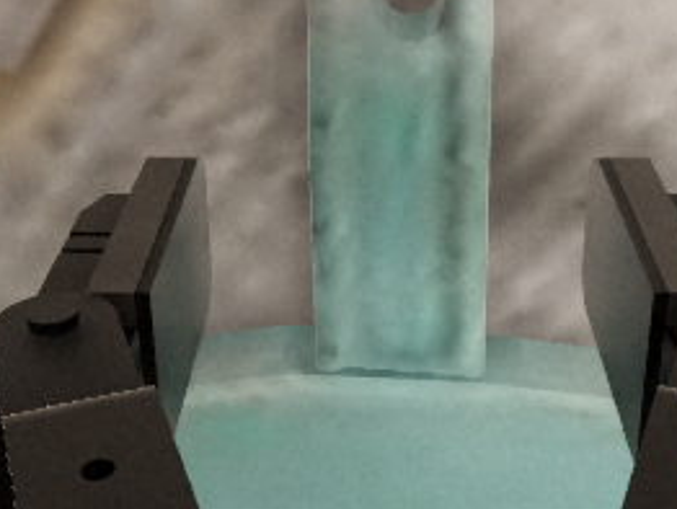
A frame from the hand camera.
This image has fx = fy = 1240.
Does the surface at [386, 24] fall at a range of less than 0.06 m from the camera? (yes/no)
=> No.
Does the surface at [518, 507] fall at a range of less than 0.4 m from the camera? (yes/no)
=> Yes.
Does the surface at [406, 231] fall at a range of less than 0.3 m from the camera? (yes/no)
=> Yes.
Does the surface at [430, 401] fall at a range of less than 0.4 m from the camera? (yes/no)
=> Yes.
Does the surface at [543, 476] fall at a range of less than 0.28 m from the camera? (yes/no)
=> Yes.
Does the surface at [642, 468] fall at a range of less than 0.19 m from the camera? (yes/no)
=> Yes.
